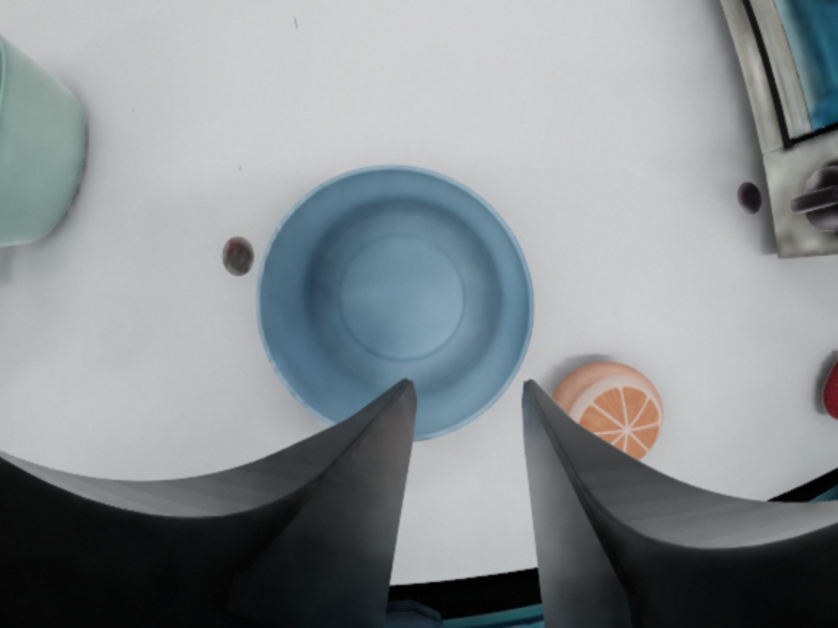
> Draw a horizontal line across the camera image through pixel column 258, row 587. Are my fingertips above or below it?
Above.
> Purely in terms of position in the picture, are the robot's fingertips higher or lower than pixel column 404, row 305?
Lower.
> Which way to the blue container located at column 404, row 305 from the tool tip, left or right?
Left.
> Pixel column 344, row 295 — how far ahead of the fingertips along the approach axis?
8.3 centimeters.
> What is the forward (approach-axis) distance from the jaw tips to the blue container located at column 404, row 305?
8.2 centimeters.
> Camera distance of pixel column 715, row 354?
24.4 centimeters.
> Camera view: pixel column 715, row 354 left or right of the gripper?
Right.
